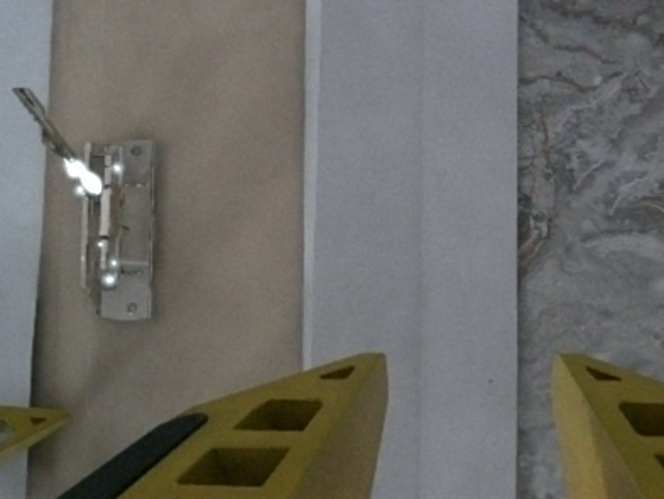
| depth to the point at (76, 146) | 29.1 cm |
| depth to the point at (453, 423) | 21.7 cm |
| depth to the point at (293, 318) | 25.6 cm |
| depth to the point at (467, 21) | 19.8 cm |
| depth to the point at (446, 119) | 20.4 cm |
| depth to the point at (352, 153) | 19.6 cm |
